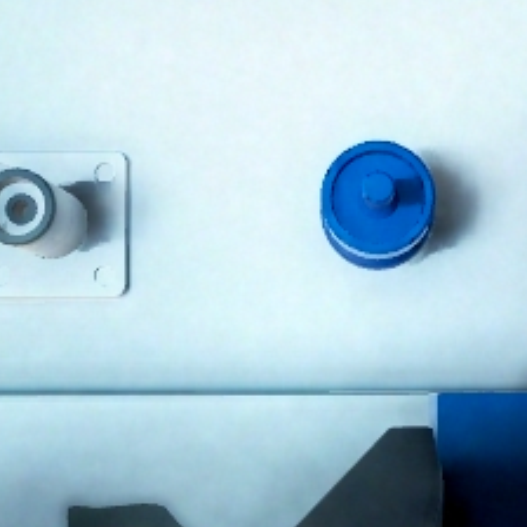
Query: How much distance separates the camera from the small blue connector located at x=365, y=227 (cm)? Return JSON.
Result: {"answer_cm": 13.3}
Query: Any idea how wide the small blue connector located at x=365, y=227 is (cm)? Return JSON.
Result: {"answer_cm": 1.2}
